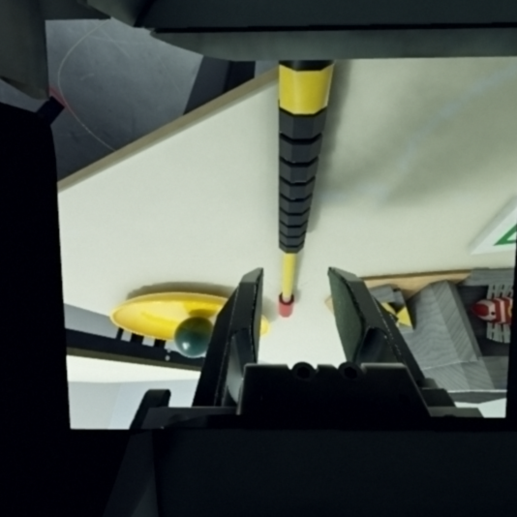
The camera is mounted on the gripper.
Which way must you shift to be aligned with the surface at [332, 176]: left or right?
Right
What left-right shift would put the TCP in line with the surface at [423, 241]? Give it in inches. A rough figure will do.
Right by 4in
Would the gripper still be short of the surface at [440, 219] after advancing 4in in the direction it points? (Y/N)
N
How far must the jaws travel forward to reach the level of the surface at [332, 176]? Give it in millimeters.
29mm
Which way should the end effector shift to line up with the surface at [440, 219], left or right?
Right
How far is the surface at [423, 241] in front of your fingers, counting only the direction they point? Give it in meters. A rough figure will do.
0.05m
